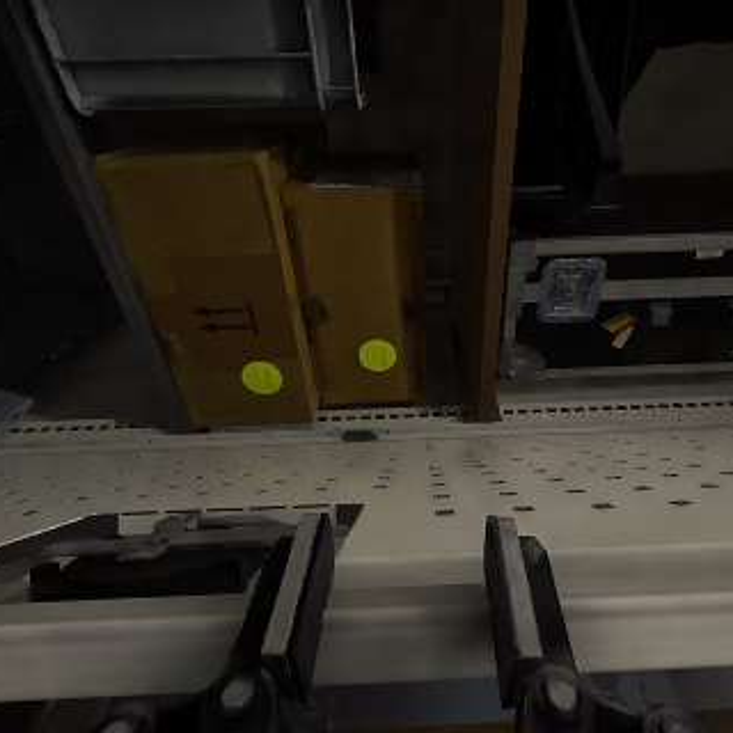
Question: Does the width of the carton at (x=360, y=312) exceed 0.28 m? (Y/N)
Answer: N

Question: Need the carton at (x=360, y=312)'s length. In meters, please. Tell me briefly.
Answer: Best guess, 0.427 m.

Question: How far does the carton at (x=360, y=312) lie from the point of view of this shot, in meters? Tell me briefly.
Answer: Roughly 0.698 m.

